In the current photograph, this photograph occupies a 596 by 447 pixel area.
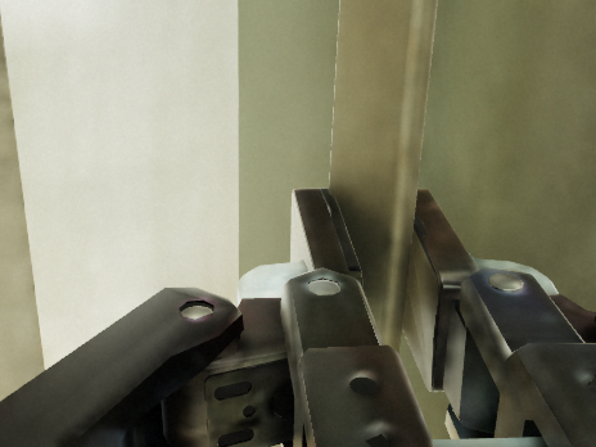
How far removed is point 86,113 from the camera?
0.439 metres

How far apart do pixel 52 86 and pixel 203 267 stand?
0.153 metres

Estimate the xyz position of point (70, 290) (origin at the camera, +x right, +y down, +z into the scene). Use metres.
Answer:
(-0.125, 0.037, 0.476)

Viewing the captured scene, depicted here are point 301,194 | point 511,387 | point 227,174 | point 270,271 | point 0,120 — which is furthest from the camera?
point 227,174

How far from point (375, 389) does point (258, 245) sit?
163 millimetres

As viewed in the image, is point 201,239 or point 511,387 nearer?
point 511,387

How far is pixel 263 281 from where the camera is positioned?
0.453 feet

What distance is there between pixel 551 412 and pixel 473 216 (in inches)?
3.35

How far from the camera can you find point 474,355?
12.9cm

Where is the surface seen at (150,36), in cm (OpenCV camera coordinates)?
(-7.5, -9.5, 44.3)

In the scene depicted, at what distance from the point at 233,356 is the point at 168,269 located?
398mm

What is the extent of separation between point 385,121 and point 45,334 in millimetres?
376

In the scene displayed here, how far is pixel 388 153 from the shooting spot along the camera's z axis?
145 mm

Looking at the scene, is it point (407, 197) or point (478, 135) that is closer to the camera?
point (407, 197)

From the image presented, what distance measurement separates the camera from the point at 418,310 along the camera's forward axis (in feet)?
0.492

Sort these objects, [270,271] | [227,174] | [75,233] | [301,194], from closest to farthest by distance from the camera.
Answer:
[270,271] → [301,194] → [75,233] → [227,174]

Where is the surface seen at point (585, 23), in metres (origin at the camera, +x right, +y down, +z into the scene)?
(0.046, -0.032, 0.145)

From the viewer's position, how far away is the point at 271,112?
0.233 m

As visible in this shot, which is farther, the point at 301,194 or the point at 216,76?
the point at 216,76

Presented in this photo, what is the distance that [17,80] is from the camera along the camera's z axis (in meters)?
0.411

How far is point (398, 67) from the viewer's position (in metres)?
0.138

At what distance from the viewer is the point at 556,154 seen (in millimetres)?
157
